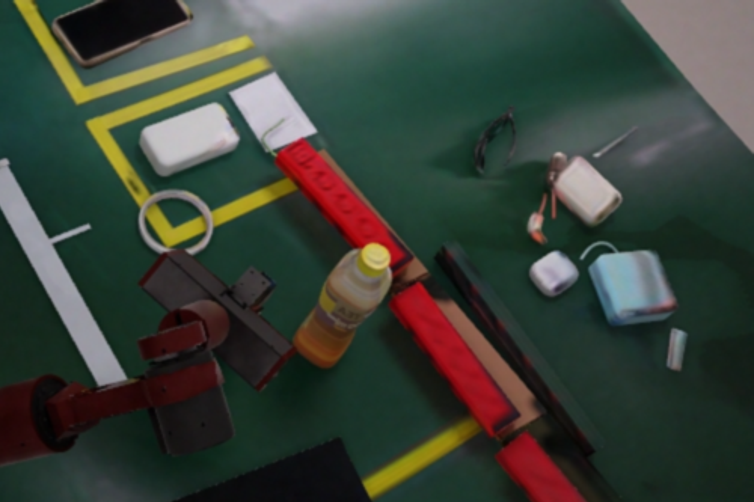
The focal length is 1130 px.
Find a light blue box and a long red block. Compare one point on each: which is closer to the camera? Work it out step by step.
Light blue box: at (625, 294), depth ~ 143.7 cm
Long red block: at (554, 475), depth ~ 128.6 cm
Depths: 128.6 < 143.7
Answer: long red block
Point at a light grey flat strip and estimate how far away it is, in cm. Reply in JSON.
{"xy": [14, 202], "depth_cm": 133.9}
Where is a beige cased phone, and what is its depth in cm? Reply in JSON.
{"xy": [119, 18], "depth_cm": 149.0}
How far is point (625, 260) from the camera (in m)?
1.463
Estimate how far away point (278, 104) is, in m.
1.495
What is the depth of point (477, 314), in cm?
141.0
